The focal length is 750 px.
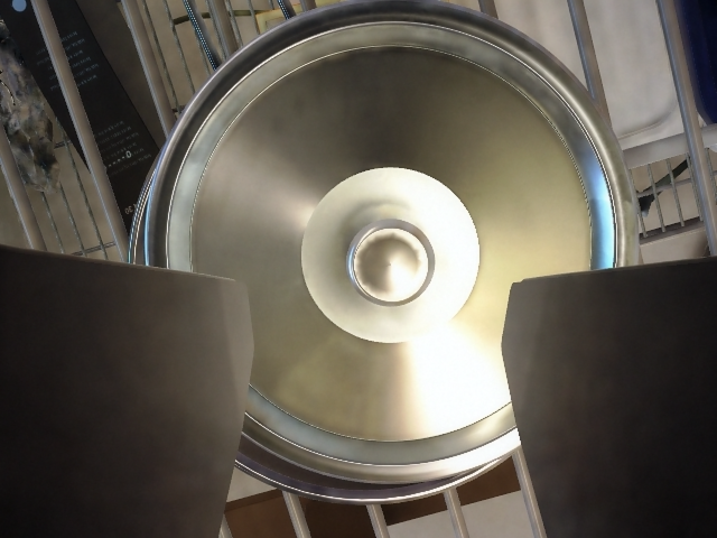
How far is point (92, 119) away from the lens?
2.101ft

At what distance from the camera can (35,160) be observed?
2.420 feet

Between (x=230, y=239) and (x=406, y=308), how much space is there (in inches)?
1.51

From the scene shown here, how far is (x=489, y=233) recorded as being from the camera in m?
0.15

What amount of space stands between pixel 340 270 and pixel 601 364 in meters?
0.09

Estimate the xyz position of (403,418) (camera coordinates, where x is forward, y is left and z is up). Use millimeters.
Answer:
(160, -10, -32)

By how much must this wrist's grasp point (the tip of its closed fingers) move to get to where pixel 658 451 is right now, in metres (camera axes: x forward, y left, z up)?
(-0.045, -0.018, -0.007)

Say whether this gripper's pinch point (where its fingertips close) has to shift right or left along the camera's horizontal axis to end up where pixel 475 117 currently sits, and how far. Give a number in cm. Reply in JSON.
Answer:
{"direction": "right", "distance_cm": 2.0}

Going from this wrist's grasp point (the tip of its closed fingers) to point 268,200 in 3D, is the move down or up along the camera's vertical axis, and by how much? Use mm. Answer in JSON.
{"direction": "up", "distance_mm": 19}

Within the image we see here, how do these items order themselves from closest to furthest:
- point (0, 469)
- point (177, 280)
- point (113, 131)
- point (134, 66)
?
point (0, 469), point (177, 280), point (113, 131), point (134, 66)

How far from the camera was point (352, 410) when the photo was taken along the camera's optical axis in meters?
0.16

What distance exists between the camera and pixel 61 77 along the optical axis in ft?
0.58

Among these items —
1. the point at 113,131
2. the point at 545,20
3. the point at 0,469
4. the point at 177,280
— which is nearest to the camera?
the point at 0,469

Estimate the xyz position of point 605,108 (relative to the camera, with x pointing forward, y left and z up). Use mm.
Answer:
(179, -59, 38)

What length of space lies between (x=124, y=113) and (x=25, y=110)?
159 mm

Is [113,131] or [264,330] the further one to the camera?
[113,131]

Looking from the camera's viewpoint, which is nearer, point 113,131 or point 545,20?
point 545,20

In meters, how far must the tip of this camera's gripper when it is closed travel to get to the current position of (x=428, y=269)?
0.05

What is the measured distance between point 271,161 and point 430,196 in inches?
1.26

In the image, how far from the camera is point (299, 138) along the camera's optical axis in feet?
0.48

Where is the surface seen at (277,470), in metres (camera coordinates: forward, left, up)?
(0.164, 0.018, -0.044)

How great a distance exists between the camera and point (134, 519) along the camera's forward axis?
0.05 metres

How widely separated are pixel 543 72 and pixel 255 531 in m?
0.81

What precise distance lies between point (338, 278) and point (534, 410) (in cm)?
7.4

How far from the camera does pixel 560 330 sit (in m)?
0.07

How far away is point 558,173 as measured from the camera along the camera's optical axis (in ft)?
0.49
